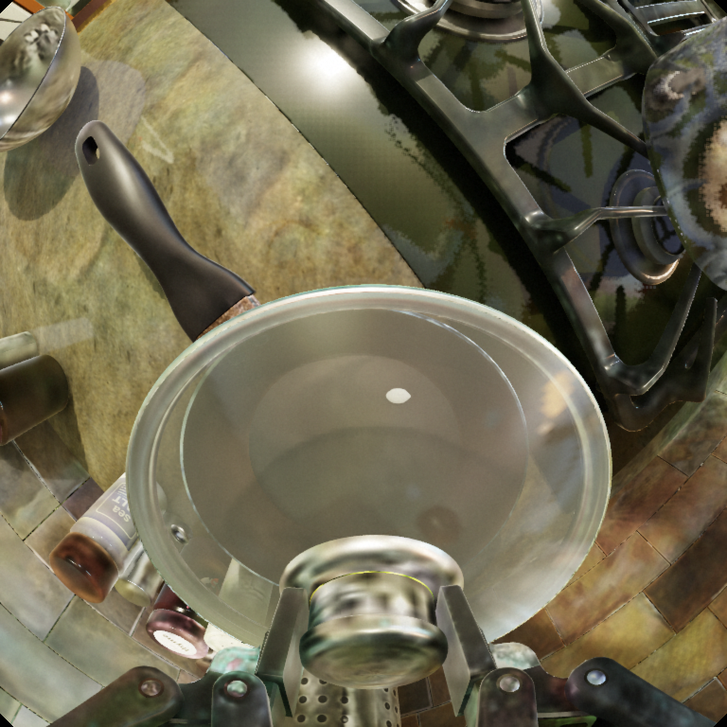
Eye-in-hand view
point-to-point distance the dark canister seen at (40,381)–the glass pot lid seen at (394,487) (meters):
0.252
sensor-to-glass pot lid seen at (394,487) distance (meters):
0.086
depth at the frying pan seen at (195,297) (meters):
0.151
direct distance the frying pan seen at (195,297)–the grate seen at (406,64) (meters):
0.162
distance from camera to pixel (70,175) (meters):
0.163
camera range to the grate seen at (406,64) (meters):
0.133
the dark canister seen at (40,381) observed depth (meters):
0.171
